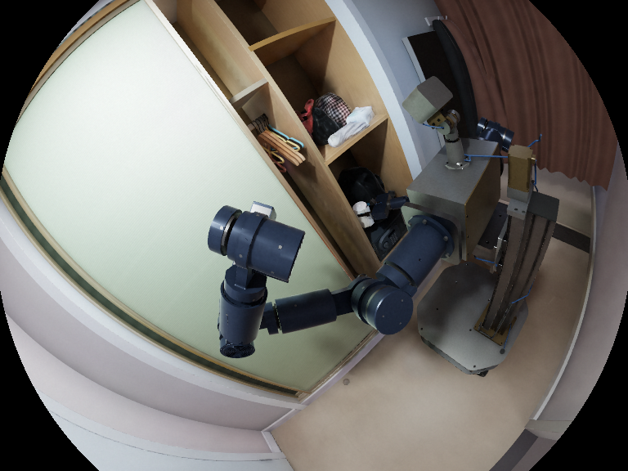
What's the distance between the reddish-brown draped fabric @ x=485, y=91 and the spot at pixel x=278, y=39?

About 142.5 centimetres

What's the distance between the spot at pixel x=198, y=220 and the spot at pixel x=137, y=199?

About 21.4 centimetres

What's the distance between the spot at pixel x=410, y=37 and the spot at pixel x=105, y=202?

About 146.2 centimetres

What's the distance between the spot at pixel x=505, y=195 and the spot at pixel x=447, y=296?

About 149.2 centimetres

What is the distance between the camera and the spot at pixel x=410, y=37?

About 70.7 centimetres

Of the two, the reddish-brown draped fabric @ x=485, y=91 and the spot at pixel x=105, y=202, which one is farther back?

The reddish-brown draped fabric @ x=485, y=91

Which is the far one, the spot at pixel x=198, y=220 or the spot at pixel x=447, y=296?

The spot at pixel x=447, y=296

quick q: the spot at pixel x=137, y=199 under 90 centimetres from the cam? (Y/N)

Y

